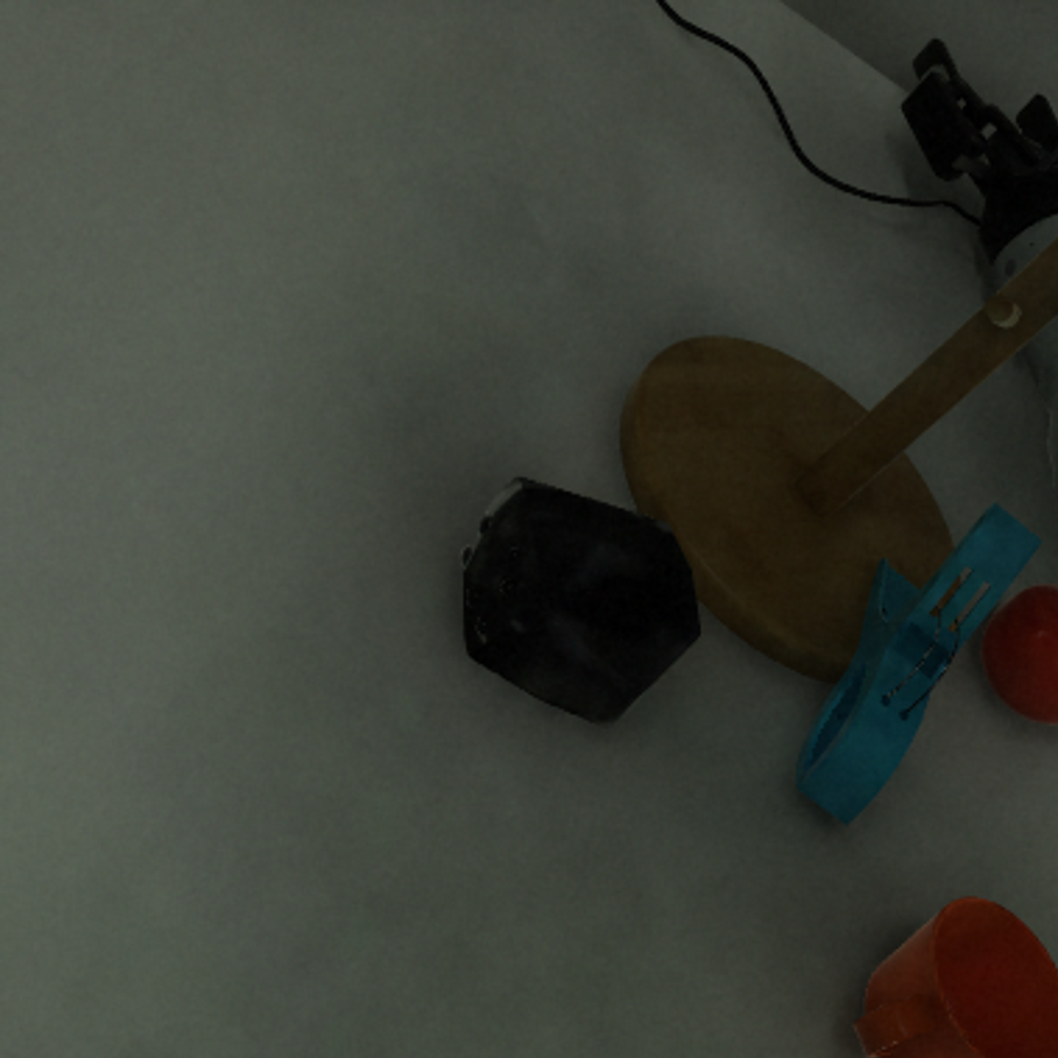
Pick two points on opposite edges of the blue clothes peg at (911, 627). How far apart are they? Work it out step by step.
Actual size ~ 12.3 cm
Edge pixels: (805, 795), (992, 502)
Size in the image = sqrt((992 - 805)**2 + (795 - 502)**2) = 348 px
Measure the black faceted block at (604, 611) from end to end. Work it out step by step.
Actual size ~ 7.6 cm
Edge pixels: (469, 544), (686, 653)
Size in the image = sqrt((686 - 469)**2 + (653 - 544)**2) = 243 px
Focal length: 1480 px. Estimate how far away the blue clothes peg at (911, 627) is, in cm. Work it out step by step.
Distance from the camera = focal length * actual size / size in the image = 1480 * 12.3 / 348 = 52.3 cm
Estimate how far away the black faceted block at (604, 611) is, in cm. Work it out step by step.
Distance from the camera = focal length * actual size / size in the image = 1480 * 7.6 / 243 = 46.3 cm
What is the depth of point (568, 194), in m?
0.64
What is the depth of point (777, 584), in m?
0.54
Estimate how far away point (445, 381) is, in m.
0.53
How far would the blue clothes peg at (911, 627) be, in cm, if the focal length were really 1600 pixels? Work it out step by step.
Distance from the camera = focal length * actual size / size in the image = 1600 * 12.3 / 348 = 56.6 cm
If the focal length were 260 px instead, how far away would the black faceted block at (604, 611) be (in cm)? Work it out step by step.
Distance from the camera = focal length * actual size / size in the image = 260 * 7.6 / 243 = 8.1 cm
